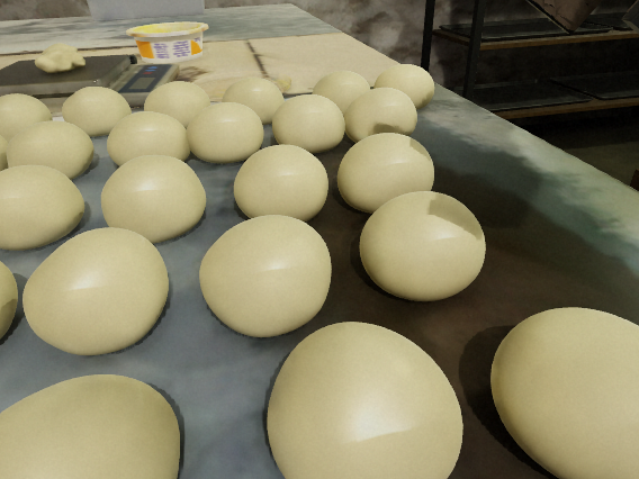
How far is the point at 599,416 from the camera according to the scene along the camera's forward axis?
0.127 m

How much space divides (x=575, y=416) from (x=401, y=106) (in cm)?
28.1

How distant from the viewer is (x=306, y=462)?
0.407ft

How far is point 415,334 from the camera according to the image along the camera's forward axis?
19.9 cm

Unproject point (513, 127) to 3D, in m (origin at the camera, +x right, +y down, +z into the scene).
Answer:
(0.168, -0.097, 0.409)

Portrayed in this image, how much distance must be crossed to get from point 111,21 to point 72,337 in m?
1.222

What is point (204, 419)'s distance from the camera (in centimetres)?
16.5

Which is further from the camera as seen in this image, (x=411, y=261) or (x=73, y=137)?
(x=73, y=137)

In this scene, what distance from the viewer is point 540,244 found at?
0.254 metres

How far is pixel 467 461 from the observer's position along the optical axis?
5.95 inches

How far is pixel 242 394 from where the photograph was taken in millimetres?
174

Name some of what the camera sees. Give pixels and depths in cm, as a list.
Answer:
- dough ball (263, 295): 18.2 cm

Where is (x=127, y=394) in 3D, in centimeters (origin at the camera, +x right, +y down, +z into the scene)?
(-5.4, 4.4, 13.1)

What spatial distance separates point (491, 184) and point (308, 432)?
240mm

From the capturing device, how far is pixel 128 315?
0.603ft

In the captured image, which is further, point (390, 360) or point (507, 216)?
point (507, 216)

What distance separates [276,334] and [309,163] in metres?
0.113

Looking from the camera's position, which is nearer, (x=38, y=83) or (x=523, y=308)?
(x=523, y=308)
